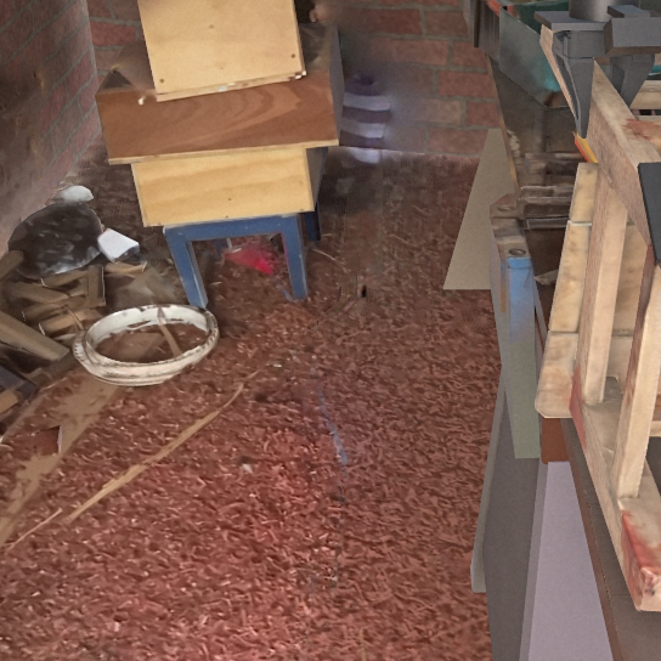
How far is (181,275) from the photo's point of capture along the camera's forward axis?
2.899m

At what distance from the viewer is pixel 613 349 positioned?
1079mm

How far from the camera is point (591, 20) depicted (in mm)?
974

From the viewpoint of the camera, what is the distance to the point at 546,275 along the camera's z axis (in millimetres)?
1354

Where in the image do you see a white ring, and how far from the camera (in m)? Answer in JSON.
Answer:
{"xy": [143, 372], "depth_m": 2.660}

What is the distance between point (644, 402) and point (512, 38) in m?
1.043

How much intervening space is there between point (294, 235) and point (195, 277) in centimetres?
26.4

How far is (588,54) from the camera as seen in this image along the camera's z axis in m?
0.976

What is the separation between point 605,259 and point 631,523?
8.02 inches

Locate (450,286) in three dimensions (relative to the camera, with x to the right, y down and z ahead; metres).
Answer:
(0.281, -0.107, 2.924)

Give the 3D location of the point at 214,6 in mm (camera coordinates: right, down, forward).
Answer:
(-224, -625, 2358)

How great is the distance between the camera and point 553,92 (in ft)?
5.714

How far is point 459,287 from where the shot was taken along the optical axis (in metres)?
2.920

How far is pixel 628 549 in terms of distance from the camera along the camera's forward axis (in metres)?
0.924

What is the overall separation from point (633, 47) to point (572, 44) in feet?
0.246
